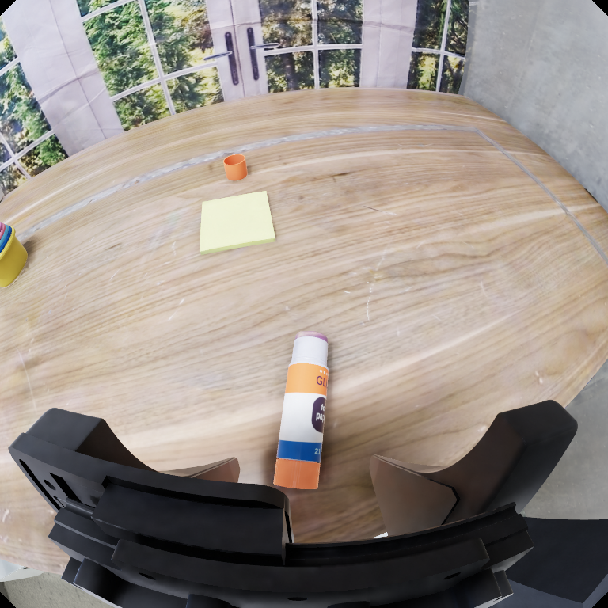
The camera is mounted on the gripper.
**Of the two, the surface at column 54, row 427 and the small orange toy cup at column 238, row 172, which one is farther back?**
The small orange toy cup at column 238, row 172 is deeper.

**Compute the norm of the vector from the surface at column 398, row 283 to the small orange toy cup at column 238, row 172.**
Approximately 22.9 cm.

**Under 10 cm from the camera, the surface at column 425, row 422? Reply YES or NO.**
NO

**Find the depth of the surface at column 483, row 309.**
Its depth is about 23.5 cm.

